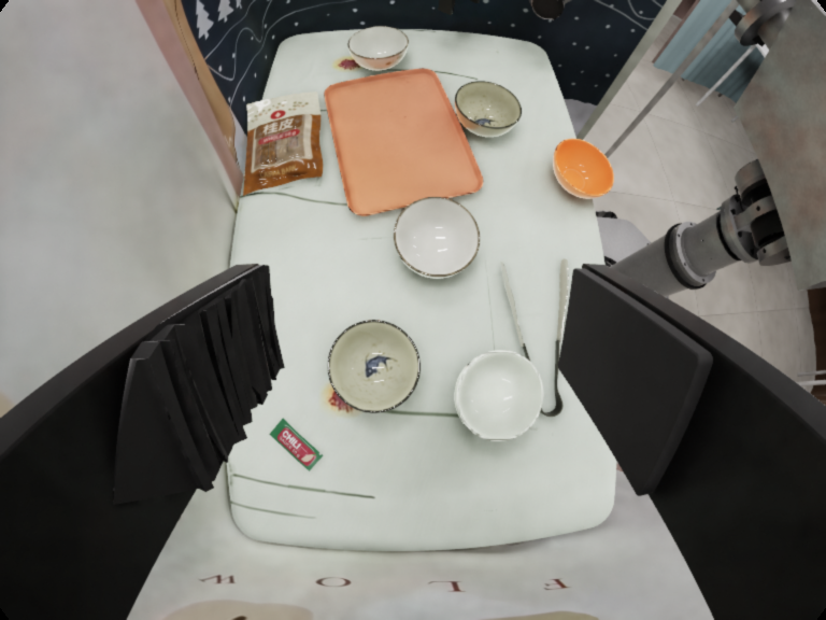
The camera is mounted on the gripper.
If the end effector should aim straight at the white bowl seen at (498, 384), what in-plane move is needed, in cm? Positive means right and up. (+11.2, -23.3)
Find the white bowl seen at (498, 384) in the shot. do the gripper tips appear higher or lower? higher
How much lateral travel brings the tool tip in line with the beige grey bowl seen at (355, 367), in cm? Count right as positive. -8.4
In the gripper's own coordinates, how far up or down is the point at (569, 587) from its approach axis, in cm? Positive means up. -35.1
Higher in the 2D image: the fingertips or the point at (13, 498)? the fingertips
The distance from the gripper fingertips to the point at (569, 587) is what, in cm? 39.6
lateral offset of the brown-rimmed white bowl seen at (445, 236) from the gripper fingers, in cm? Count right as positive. +4.0
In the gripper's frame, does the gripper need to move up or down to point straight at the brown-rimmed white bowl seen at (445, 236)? down
